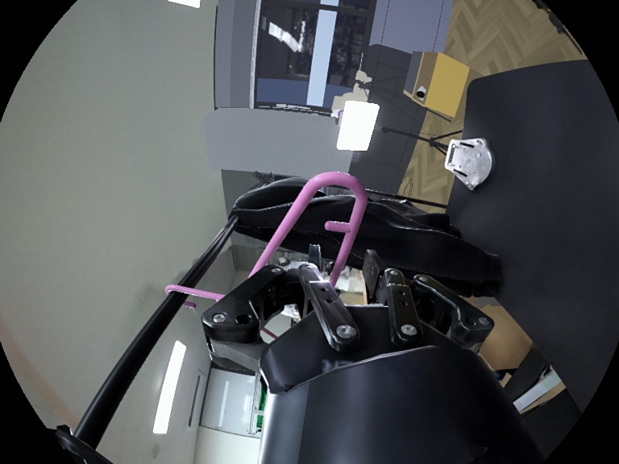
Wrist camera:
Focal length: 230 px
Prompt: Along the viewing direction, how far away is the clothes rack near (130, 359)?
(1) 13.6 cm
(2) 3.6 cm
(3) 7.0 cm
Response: (1) 13.6 cm

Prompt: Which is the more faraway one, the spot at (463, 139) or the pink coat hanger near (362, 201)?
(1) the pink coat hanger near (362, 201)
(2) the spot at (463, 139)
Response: (2) the spot at (463, 139)

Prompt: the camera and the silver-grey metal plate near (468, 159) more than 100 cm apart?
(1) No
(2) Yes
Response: (1) No

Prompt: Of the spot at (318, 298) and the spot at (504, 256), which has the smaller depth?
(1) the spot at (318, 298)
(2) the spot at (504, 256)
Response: (1) the spot at (318, 298)

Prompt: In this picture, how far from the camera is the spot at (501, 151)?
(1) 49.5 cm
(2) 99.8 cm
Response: (1) 49.5 cm

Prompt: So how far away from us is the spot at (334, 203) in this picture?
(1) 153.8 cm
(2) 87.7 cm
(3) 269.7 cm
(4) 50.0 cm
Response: (4) 50.0 cm

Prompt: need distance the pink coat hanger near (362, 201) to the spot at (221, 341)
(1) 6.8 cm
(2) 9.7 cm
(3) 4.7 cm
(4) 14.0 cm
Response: (2) 9.7 cm

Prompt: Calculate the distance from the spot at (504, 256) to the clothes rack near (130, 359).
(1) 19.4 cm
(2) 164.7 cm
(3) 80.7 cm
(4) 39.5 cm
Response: (3) 80.7 cm

